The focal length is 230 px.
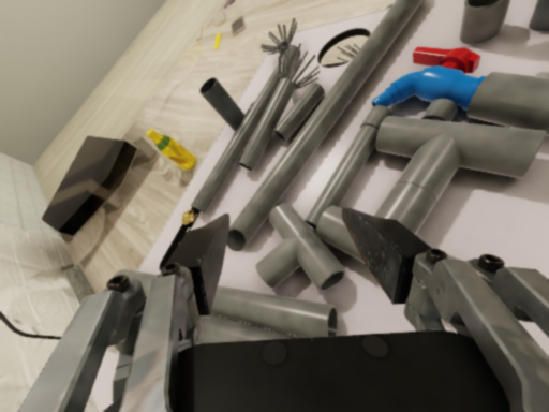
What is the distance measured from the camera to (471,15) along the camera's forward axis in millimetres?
214

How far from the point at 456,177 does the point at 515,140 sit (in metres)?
0.04

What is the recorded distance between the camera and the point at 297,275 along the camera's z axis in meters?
0.22

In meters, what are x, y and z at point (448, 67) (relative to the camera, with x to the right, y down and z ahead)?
(0.152, -0.121, 0.204)

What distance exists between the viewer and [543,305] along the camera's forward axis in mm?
45

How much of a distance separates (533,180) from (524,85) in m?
0.07

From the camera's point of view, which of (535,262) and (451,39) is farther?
(451,39)

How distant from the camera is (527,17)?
0.22 m

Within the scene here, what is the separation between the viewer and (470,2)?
0.728ft

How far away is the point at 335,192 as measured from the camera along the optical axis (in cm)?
21.3

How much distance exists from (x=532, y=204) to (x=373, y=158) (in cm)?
11.5

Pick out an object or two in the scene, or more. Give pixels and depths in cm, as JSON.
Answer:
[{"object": "long gray pipe", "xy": [339, 93], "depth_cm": 25.7}, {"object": "yellow drink bottle", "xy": [181, 158], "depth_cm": 77.4}, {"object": "plain short gray pipe", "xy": [284, 131], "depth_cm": 28.6}]

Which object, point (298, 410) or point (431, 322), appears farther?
point (431, 322)

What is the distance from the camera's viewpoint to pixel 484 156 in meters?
0.16

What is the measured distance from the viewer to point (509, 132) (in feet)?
0.51

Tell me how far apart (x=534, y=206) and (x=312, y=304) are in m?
0.17

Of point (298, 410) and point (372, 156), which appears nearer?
point (298, 410)

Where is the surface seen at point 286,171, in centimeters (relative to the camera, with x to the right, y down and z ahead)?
(1.3, -3.7, 24.8)
